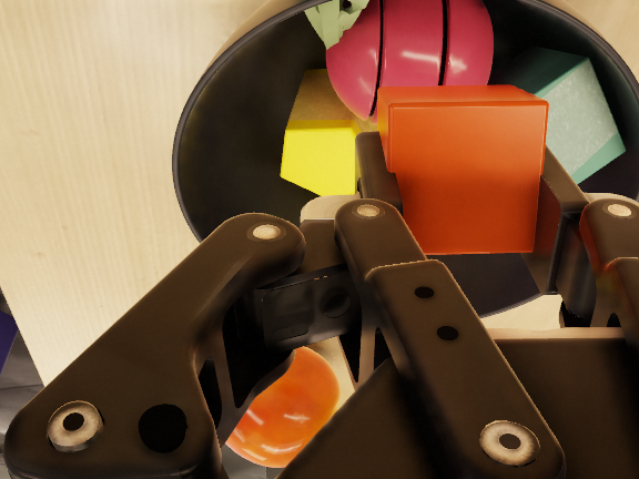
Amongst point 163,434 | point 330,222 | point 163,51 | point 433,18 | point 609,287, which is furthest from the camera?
point 163,51

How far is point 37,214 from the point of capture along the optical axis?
361 mm

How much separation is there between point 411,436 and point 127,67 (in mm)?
248

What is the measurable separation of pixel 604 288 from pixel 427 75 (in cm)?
13.0

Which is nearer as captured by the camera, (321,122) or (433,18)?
(433,18)

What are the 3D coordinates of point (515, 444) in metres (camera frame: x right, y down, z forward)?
(0.020, 0.021, 0.068)

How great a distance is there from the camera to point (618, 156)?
0.248 meters

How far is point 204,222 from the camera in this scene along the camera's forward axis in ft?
0.887

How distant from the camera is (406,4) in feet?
0.704

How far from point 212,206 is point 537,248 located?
0.162 metres

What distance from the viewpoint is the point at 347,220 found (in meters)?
0.116

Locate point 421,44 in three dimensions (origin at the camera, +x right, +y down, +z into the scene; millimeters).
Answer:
(32, -62, 214)

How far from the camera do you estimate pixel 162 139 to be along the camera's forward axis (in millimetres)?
317

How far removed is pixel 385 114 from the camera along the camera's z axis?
14.0 centimetres

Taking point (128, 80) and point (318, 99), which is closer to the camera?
point (318, 99)

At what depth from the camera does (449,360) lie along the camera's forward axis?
8.0 centimetres

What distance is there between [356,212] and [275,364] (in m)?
0.030
